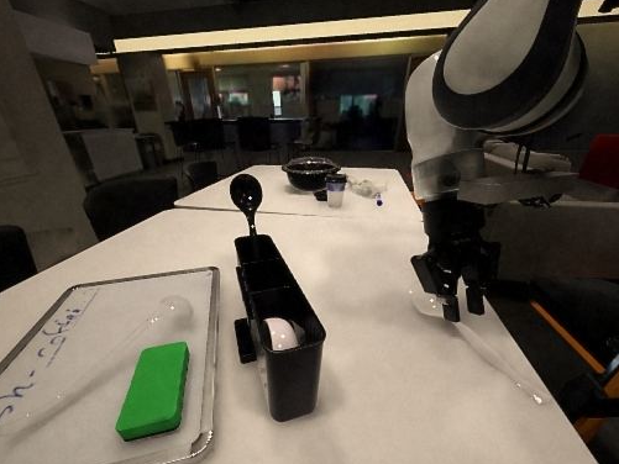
| the black open box at [282, 293] observed depth | 12.2 in |
| the spot at pixel [455, 158] z-depth | 13.6 in |
| camera proximity the round container at [293, 164] vs the clear spoon at [505, 367] | The clear spoon |
| the black spoon at [244, 199] distance from lens | 18.6 in |
